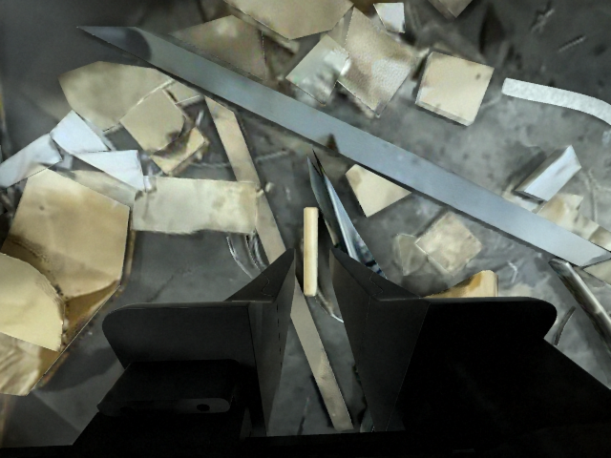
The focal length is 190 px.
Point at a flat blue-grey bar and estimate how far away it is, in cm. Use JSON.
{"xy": [501, 216], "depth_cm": 14.8}
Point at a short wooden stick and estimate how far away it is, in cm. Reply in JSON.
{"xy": [313, 255], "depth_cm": 14.3}
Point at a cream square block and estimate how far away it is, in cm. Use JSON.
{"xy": [466, 81], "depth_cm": 13.3}
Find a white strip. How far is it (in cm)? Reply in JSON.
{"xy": [604, 108], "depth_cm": 14.3}
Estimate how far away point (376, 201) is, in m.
0.14
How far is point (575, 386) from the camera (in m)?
0.03
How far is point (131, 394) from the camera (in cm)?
3.5
